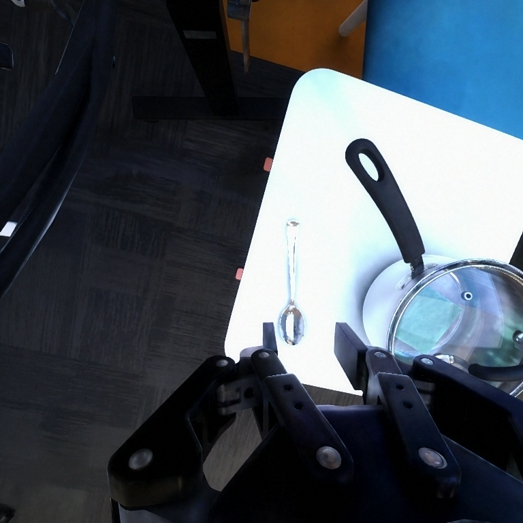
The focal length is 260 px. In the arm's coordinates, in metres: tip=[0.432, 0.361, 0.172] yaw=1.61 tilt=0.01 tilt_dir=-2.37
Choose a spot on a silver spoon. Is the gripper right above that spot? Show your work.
Silver spoon: at (291, 334)
Spot straight below the gripper: (277, 271)
Error right in the picture ≈ 0.021 m
Error up in the picture ≈ -0.089 m
Picture right, in the arm's axes = (cos(yaw), sin(yaw)) = (cos(1.61), sin(1.61)) = (-0.039, 0.999)
Picture up, in the arm's axes = (-sin(yaw), cos(yaw)) = (-0.999, -0.039)
Move = error right × picture right + error up × picture up = 0.021 × (-0.039, 0.999) + (-0.089) × (-0.999, -0.039) = (0.088, 0.024) m
New position = tip + move = (0.432, 0.361) + (0.088, 0.024) = (0.520, 0.385) m
Length of the move = √(0.088² + 0.024²) = 0.091 m
Lined up (within 0.02 m)? 0.091 ≥ 0.02, so no
